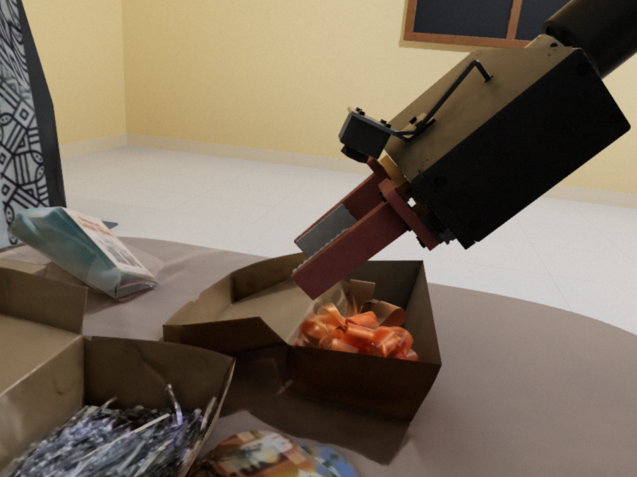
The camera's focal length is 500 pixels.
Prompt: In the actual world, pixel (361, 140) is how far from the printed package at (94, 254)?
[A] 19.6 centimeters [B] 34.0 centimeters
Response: [B] 34.0 centimeters

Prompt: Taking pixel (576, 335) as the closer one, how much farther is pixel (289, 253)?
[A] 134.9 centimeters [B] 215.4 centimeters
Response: [A] 134.9 centimeters

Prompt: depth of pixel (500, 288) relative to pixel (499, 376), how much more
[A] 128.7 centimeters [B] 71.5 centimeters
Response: [A] 128.7 centimeters

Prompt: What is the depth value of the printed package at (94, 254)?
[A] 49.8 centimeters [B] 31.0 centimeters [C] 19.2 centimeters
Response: [A] 49.8 centimeters

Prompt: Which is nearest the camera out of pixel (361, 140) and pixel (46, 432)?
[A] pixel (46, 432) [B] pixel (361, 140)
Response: [B] pixel (361, 140)

